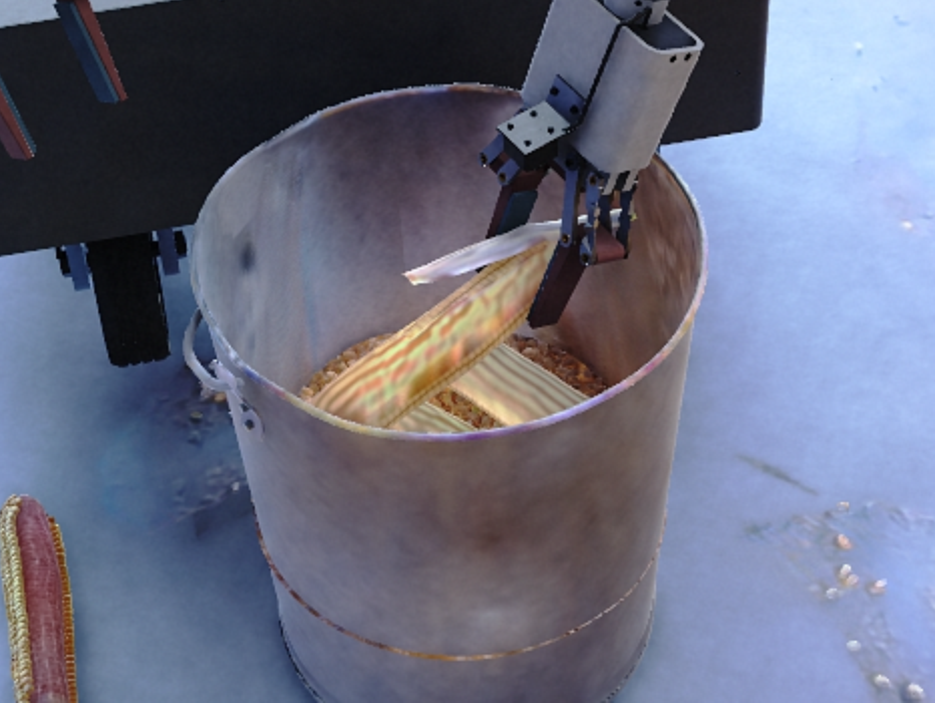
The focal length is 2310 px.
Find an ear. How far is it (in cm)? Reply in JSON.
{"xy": [388, 368], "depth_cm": 133.3}
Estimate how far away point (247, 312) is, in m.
1.481
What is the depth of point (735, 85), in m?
1.592
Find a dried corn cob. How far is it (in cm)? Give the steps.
Location: (29, 551)
Edges: (6, 602), (71, 596)
Size in the image = sqrt((71 - 6)^2 + (602 - 596)^2) = 65 px
Real size ≈ 4.6 cm
Depth = focal length * real size / size in the image = 2310 * 4.6 / 65 = 163.5 cm
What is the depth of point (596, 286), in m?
1.523
